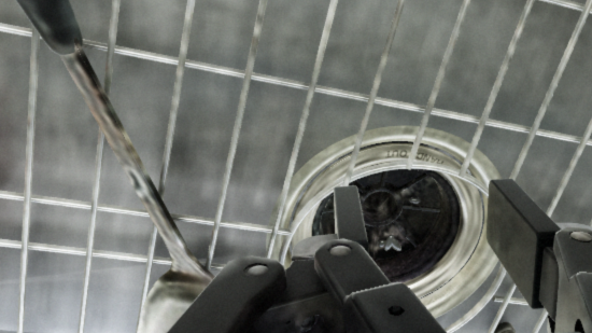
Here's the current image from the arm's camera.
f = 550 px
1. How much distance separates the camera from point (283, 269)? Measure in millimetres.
121
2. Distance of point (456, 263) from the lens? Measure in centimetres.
33.2
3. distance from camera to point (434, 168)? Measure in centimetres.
25.5
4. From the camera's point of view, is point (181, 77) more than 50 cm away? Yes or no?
no
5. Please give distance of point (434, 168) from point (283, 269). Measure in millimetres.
152
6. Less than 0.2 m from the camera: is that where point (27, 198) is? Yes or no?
no
